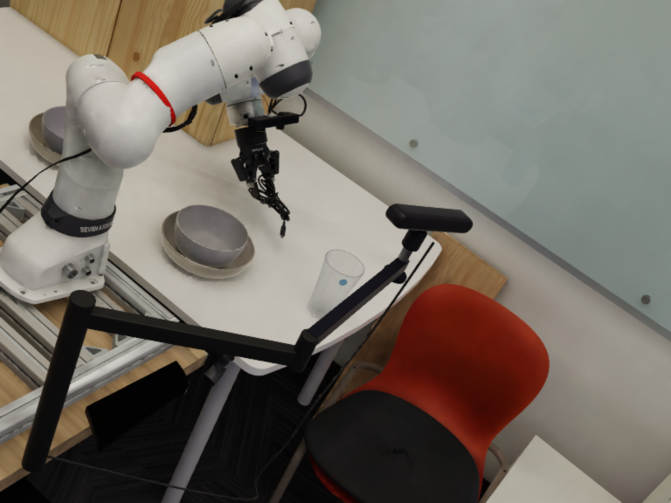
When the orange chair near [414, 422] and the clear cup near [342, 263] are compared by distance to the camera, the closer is the clear cup.
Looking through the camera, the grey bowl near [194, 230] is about 1.96 metres away.
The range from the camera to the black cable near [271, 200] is 2.02 metres.
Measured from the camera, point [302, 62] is 1.53 metres away.
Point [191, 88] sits 1.40 metres from the camera.
